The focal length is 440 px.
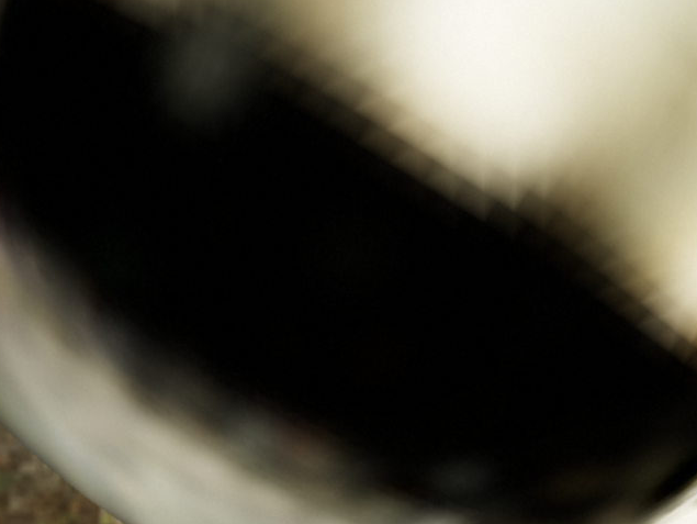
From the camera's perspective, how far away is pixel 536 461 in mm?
561

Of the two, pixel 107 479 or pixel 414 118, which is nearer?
pixel 414 118

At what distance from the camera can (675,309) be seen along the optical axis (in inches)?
16.17

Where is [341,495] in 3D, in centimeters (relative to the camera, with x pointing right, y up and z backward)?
(-1.6, -41.4, -69.6)

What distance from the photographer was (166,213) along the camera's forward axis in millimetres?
517

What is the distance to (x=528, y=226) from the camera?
0.42 meters

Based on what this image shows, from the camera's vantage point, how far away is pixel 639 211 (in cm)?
37.8

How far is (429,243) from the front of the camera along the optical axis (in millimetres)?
452

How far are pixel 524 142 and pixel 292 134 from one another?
0.23 metres

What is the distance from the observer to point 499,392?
0.52m

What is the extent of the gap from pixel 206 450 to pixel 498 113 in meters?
0.73

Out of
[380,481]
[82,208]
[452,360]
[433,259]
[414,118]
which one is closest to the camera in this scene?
[414,118]

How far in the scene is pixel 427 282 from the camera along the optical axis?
0.47 metres

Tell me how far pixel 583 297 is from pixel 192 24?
0.53 meters

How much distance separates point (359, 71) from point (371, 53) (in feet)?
0.07

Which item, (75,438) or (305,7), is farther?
(75,438)

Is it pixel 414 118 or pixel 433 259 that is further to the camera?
pixel 433 259

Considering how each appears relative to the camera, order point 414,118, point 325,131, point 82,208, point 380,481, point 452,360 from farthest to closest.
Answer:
1. point 380,481
2. point 82,208
3. point 452,360
4. point 325,131
5. point 414,118

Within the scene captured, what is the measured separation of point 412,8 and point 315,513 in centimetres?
83.1

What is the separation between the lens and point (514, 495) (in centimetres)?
60.6

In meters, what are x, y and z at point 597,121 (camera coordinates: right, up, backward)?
(0.238, 0.133, -0.354)

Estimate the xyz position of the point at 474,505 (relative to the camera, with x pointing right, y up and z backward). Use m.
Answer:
(0.207, -0.414, -0.636)

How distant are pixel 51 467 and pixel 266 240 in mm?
1272
